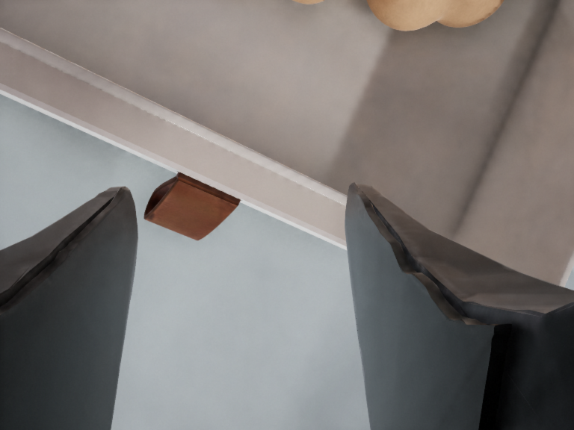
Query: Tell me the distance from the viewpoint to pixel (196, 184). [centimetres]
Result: Its depth is about 19.3cm.
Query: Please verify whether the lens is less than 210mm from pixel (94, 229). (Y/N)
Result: Y
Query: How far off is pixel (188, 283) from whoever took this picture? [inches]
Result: Its depth is about 10.3in.
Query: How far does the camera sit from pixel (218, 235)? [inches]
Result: Looks like 10.4in.
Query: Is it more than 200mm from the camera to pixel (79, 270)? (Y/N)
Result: N
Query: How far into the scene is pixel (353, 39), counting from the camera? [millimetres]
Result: It's about 259mm away.
